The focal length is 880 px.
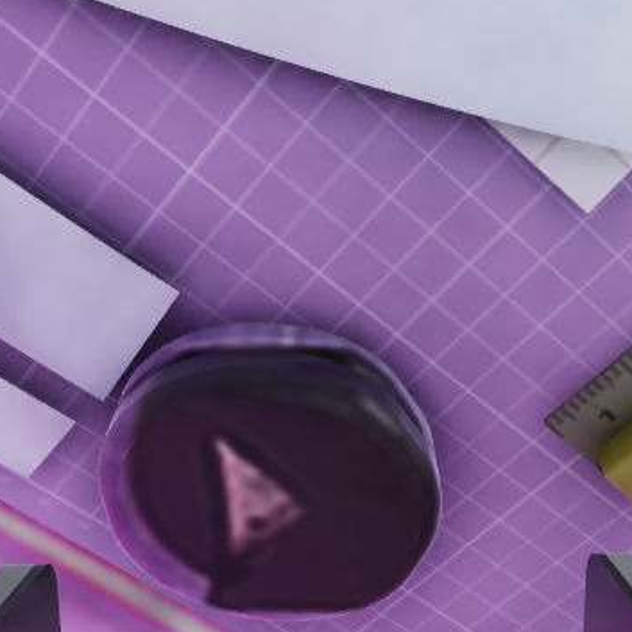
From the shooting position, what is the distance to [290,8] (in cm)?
13.5

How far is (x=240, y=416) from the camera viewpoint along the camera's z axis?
6.27 inches

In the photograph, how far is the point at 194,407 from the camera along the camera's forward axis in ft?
0.521

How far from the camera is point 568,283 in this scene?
6.59 inches

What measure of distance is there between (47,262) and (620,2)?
0.104m

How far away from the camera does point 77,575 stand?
196 mm

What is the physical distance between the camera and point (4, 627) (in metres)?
0.117

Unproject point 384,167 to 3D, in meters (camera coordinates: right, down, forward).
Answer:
(0.012, -0.026, 0.159)

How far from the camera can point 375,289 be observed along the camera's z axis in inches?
6.67

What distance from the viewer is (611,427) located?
0.588ft

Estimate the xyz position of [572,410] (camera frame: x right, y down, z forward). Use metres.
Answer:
(0.053, 0.020, 0.178)
